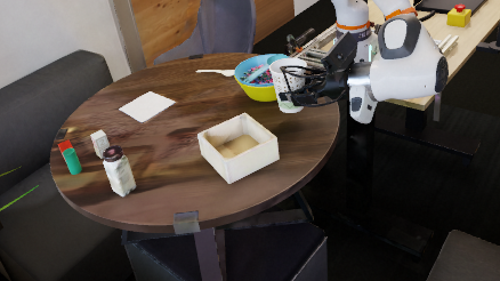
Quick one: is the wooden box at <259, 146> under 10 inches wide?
Yes.
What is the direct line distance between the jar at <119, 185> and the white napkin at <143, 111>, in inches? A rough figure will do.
~13 inches.
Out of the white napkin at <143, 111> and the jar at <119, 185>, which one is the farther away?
The white napkin.
